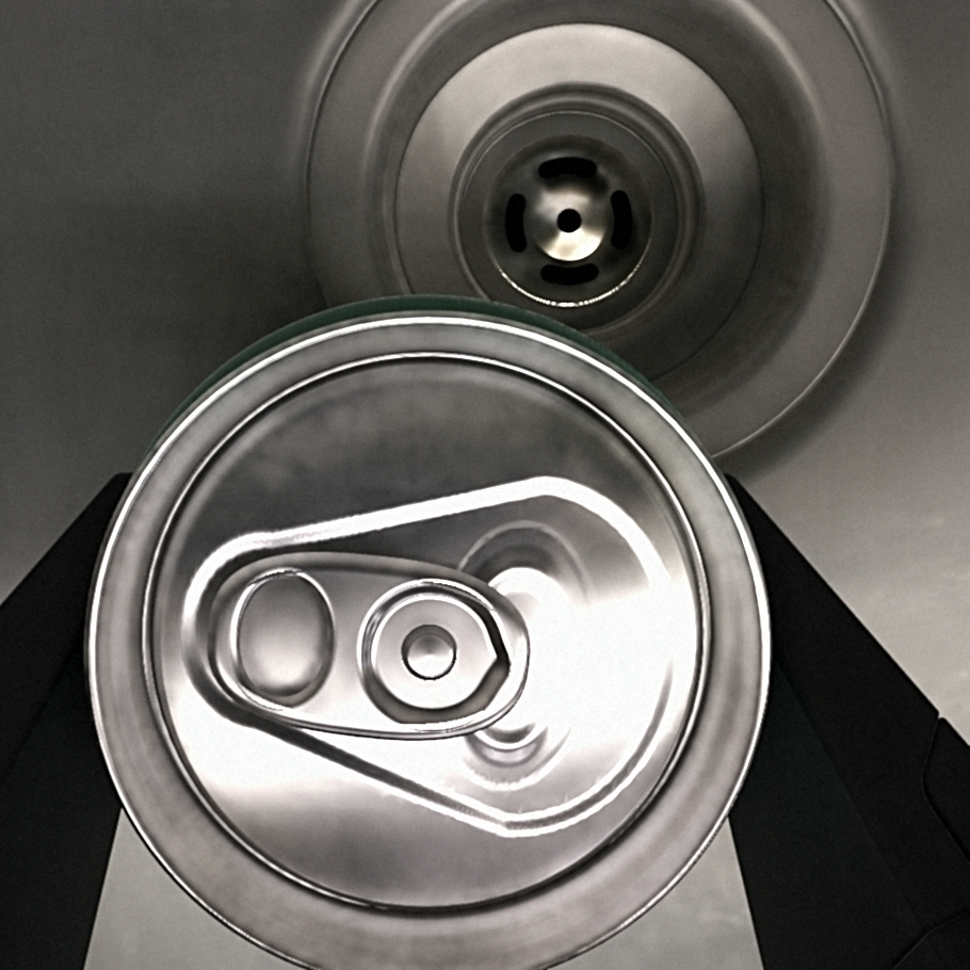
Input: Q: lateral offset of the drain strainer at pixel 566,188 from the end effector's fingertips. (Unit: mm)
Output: right 36
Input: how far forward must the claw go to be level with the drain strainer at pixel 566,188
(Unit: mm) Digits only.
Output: 140
